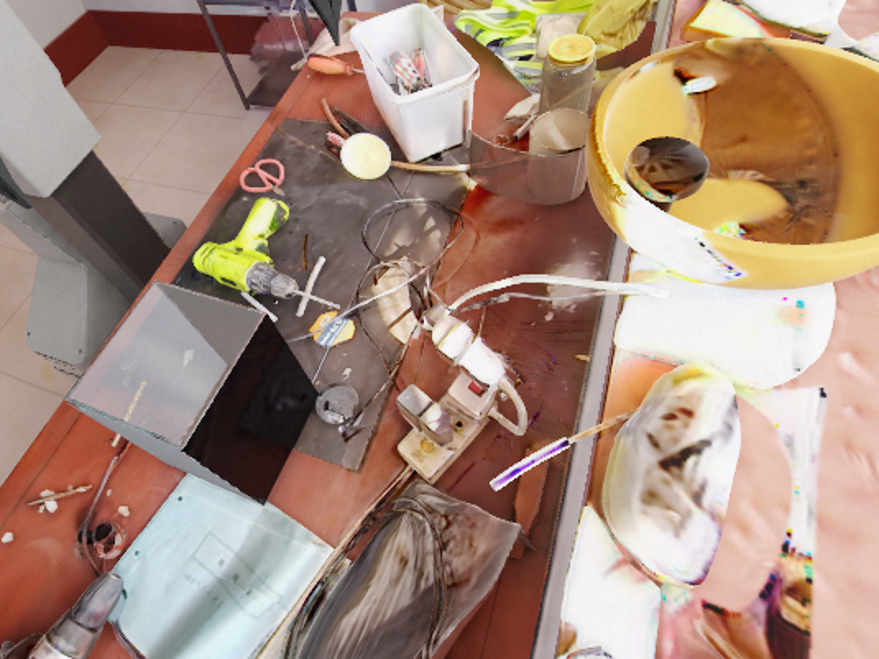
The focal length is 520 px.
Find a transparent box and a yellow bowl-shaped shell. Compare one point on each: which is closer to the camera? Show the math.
Transparent box: pixel (194, 370), depth ~ 65.8 cm
Yellow bowl-shaped shell: pixel (812, 171), depth ~ 46.5 cm
Depths: 46.5 < 65.8
Closer: yellow bowl-shaped shell
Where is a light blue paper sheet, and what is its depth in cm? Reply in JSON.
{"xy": [207, 582], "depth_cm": 56.7}
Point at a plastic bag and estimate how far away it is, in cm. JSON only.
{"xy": [400, 622], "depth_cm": 47.9}
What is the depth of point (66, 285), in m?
1.273
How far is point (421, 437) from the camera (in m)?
0.596
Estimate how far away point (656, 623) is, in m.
0.315
